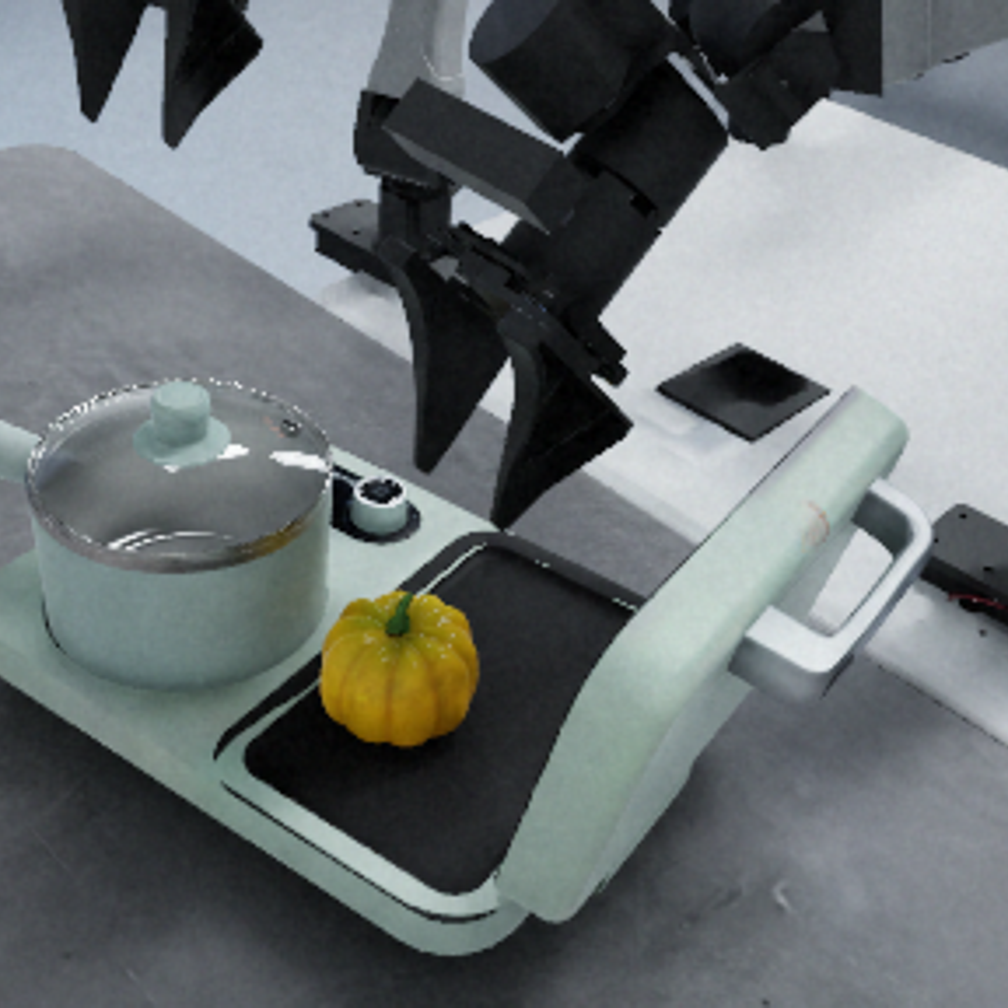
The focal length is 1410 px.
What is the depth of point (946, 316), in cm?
120.8
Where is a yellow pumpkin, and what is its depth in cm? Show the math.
Pixel: (421, 659)
Edge pixels: (322, 668), (479, 668)
Apparent size = 479 - 322 = 157 px
Physical size ≈ 7.9 cm
Distance = focal length × physical size / apparent size = 1410 × 7.9 / 157 = 70.9 cm
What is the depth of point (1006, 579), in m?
0.902
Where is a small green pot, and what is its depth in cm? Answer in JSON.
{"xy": [89, 607], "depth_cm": 70.8}
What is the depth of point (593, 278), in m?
0.624
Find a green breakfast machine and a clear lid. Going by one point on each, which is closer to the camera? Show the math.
Green breakfast machine: at (614, 701), depth ≈ 50.0 cm
Clear lid: at (117, 484), depth ≈ 70.1 cm
Compare the depths: 50.0 < 70.1
Answer: green breakfast machine
